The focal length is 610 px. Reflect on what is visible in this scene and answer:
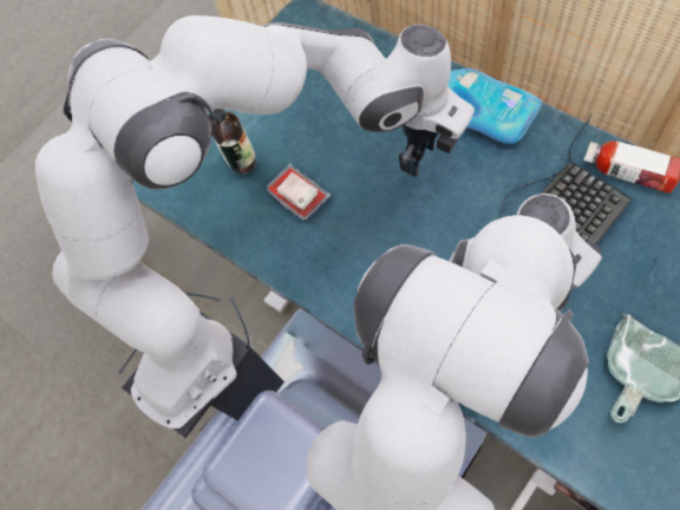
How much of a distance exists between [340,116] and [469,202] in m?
0.38

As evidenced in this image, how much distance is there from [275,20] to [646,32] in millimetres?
908

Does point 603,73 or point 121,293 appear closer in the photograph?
point 121,293

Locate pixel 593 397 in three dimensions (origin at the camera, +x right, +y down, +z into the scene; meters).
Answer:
(0.470, 0.264, 1.126)

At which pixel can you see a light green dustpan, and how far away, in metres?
(635,359), 1.112 metres

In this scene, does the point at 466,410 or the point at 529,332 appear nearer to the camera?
the point at 529,332

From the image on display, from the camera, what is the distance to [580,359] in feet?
1.65

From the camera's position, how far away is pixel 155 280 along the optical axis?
0.92 metres

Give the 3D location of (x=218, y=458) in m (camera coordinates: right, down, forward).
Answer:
(-0.223, 0.376, 1.143)

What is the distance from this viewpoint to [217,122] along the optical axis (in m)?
1.27

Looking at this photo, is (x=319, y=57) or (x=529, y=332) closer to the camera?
(x=529, y=332)

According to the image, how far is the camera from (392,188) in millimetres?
1361

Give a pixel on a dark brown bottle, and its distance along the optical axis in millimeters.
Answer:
(242, 159), 1368 millimeters

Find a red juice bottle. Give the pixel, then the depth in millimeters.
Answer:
[651,167], 1237 millimeters

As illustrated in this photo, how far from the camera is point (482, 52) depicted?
70.36 inches

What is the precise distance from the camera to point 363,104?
940 mm

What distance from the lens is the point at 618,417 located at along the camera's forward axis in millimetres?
1065

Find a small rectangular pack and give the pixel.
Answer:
(302, 198)

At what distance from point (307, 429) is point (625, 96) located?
118.8 centimetres

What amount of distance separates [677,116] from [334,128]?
0.89 m

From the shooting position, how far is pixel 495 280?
0.56 metres
